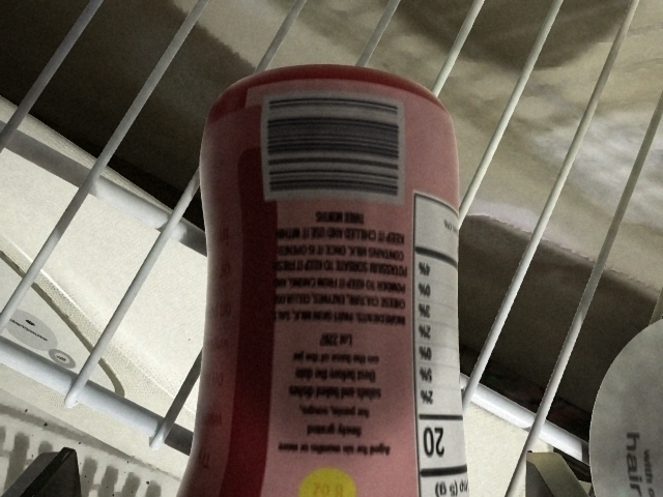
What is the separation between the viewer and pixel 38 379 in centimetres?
19.3

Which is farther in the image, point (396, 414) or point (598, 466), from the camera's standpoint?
point (598, 466)

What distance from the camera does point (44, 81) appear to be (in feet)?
0.665

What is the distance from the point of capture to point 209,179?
168 mm

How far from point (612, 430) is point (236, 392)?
121 millimetres

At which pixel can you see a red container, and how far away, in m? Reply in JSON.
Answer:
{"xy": [311, 267], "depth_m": 0.148}

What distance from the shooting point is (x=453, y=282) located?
0.546 feet

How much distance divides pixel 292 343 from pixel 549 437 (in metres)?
0.116

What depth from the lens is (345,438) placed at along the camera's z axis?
140 millimetres

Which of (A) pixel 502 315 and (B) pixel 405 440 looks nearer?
(B) pixel 405 440

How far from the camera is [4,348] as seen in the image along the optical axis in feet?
0.628

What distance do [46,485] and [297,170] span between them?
0.076 m

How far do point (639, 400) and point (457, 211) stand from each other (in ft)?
0.272

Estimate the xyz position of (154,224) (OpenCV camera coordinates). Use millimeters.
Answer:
(-50, -7, 206)

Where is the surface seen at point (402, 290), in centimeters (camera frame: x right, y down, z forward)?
(1.5, 0.9, 15.1)

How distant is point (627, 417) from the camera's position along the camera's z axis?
0.207 meters

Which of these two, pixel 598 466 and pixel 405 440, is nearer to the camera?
pixel 405 440

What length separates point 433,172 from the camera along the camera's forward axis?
162mm
